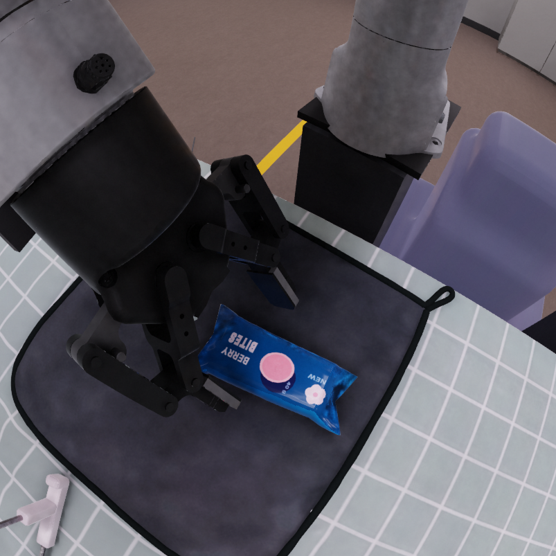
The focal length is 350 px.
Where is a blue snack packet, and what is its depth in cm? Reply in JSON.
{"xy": [275, 359], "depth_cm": 23.5}
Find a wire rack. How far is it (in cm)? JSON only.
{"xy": [56, 497], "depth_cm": 19.5}
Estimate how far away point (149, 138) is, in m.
0.111
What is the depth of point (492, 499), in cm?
21.6
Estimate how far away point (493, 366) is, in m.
0.272
